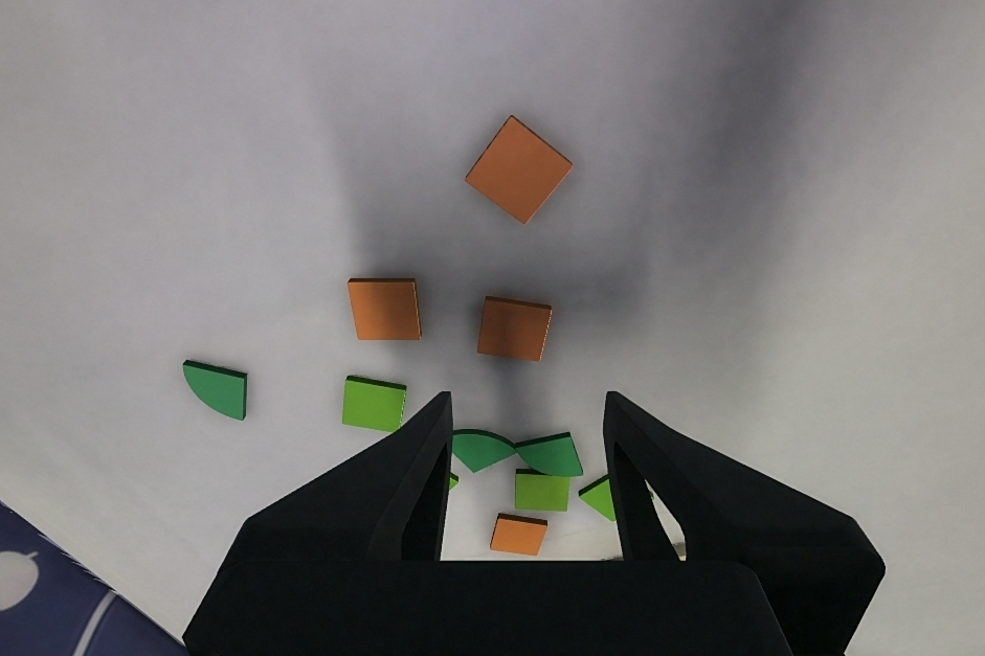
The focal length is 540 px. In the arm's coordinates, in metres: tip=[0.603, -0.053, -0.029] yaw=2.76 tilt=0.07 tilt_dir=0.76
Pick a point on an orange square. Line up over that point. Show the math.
Orange square: at (515, 339)
Spot straight below the gripper: (527, 293)
Error right in the image ≈ -0.005 m
Error up in the image ≈ -0.018 m
Image right, in the arm's axes = (cos(yaw), sin(yaw)) = (cos(2.76), sin(2.76)) = (-0.928, 0.372)
Image up, in the arm's axes = (-sin(yaw), cos(yaw)) = (-0.372, -0.928)
Move = error right * image right + error up * image up = -0.005 * (-0.928, 0.372) + (-0.018) * (-0.372, -0.928) = (0.011, 0.015) m
New position = tip + move = (0.603, -0.053) + (0.011, 0.015) = (0.614, -0.038) m
Length of the move = sqrt(0.011^2 + 0.015^2) = 0.019 m
Lined up before moving (within 0.02 m)? 0.019 < 0.02, so yes
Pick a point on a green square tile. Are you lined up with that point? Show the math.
Green square tile: at (375, 397)
Spot straight below the gripper: (527, 293)
Error right in the image ≈ -0.064 m
Error up in the image ≈ -0.049 m
Image right, in the arm's axes = (cos(yaw), sin(yaw)) = (cos(2.76), sin(2.76)) = (-0.928, 0.372)
Image up, in the arm's axes = (-sin(yaw), cos(yaw)) = (-0.372, -0.928)
Move = error right * image right + error up * image up = -0.064 * (-0.928, 0.372) + (-0.049) * (-0.372, -0.928) = (0.078, 0.022) m
New position = tip + move = (0.603, -0.053) + (0.078, 0.022) = (0.681, -0.031) m
Length of the move = sqrt(0.078^2 + 0.022^2) = 0.081 m
Lined up (within 0.02 m)? 0.081 >= 0.02, so no
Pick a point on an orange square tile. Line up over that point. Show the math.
Orange square tile: at (530, 539)
Spot straight below the gripper: (527, 293)
Error right in the image ≈ 0.004 m
Error up in the image ≈ -0.144 m
Image right, in the arm's axes = (cos(yaw), sin(yaw)) = (cos(2.76), sin(2.76)) = (-0.928, 0.372)
Image up, in the arm's axes = (-sin(yaw), cos(yaw)) = (-0.372, -0.928)
Move = error right * image right + error up * image up = 0.004 * (-0.928, 0.372) + (-0.144) * (-0.372, -0.928) = (0.050, 0.135) m
New position = tip + move = (0.603, -0.053) + (0.050, 0.135) = (0.653, 0.082) m
Length of the move = sqrt(0.050^2 + 0.135^2) = 0.144 m
Lined up before moving (within 0.02 m)? 0.144 >= 0.02, so no
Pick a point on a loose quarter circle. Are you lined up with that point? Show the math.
Loose quarter circle: at (556, 454)
Spot straight below the gripper: (527, 293)
Error right in the image ≈ 0.014 m
Error up in the image ≈ -0.082 m
Image right, in the arm's axes = (cos(yaw), sin(yaw)) = (cos(2.76), sin(2.76)) = (-0.928, 0.372)
Image up, in the arm's axes = (-sin(yaw), cos(yaw)) = (-0.372, -0.928)
Move = error right * image right + error up * image up = 0.014 * (-0.928, 0.372) + (-0.082) * (-0.372, -0.928) = (0.018, 0.081) m
New position = tip + move = (0.603, -0.053) + (0.018, 0.081) = (0.621, 0.028) m
Length of the move = sqrt(0.018^2 + 0.081^2) = 0.083 m
Lined up (within 0.02 m)? 0.083 >= 0.02, so no
